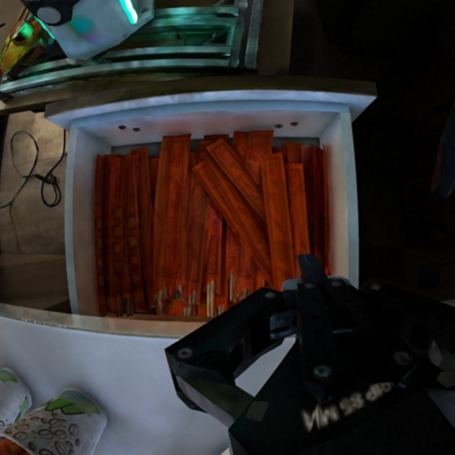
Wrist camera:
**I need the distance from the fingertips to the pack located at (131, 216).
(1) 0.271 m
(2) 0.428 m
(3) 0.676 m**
(1) 0.271 m

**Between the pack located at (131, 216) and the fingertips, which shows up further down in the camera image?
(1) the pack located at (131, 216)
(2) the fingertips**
(2) the fingertips

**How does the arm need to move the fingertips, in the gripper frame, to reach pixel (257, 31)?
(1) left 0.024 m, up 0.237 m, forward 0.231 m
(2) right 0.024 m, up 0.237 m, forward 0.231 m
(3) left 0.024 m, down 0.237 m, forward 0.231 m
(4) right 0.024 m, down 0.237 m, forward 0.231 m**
(1) left 0.024 m, up 0.237 m, forward 0.231 m

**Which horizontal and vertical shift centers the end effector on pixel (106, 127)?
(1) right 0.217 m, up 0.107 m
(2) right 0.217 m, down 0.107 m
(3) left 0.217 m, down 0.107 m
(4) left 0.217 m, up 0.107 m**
(4) left 0.217 m, up 0.107 m

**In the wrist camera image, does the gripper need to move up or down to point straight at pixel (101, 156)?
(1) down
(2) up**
(2) up

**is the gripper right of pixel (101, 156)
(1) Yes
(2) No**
(1) Yes

